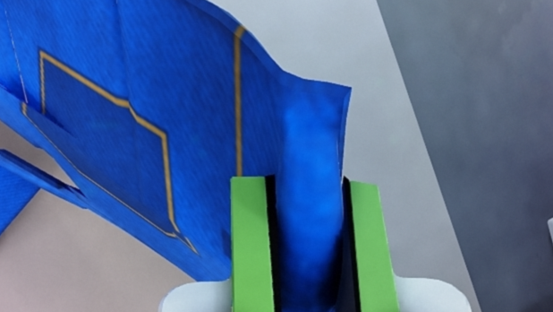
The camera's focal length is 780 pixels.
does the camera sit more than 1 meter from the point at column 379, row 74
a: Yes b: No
a

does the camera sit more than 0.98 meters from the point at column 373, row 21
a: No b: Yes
b

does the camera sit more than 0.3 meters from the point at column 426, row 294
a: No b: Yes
a

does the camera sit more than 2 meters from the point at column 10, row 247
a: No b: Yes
a

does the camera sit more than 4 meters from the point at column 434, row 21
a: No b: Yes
a

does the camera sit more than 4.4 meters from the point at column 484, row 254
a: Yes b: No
b

